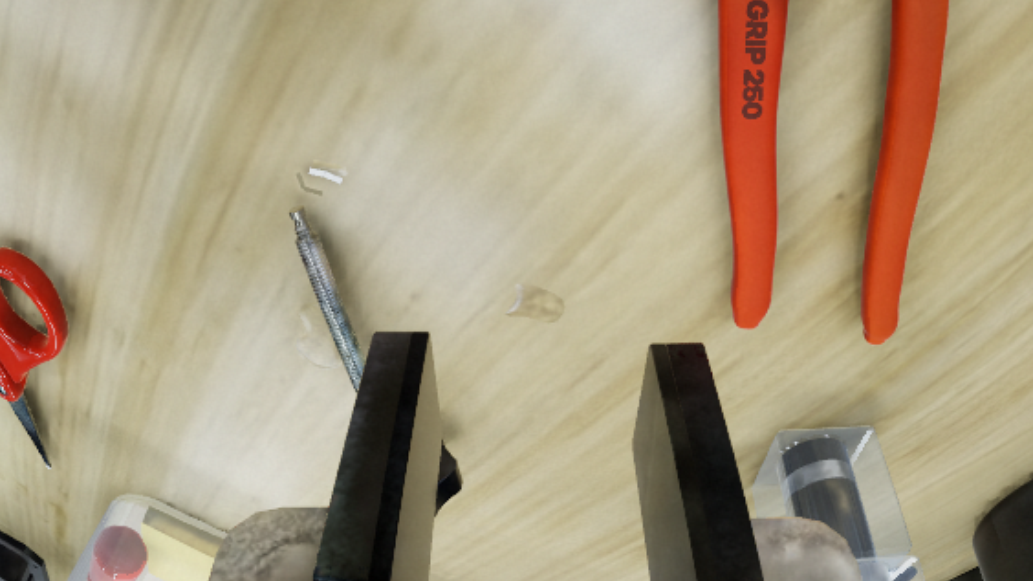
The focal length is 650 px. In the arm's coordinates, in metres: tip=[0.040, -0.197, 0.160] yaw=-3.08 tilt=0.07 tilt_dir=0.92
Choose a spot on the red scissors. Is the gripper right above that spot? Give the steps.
Red scissors: pixel (4, 347)
Going straight down, the gripper lands at: (547, 147)
Gap right in the image ≈ -0.190 m
Gap up in the image ≈ -0.067 m
Image right, in the arm's axes = (cos(yaw), sin(yaw)) = (cos(-3.08), sin(-3.08)) = (-0.998, -0.062)
Image up, in the arm's axes = (-sin(yaw), cos(yaw)) = (0.062, -0.998)
Move = gap right × image right + gap up × image up = -0.190 × (-0.998, -0.062) + (-0.067) × (0.062, -0.998) = (0.185, 0.079) m
Goal = tip + move = (0.040, -0.197) + (0.185, 0.079) = (0.225, -0.118) m
Length of the move = √(0.185² + 0.079²) = 0.201 m
Lined up (within 0.02 m)? 0.201 ≥ 0.02, so no
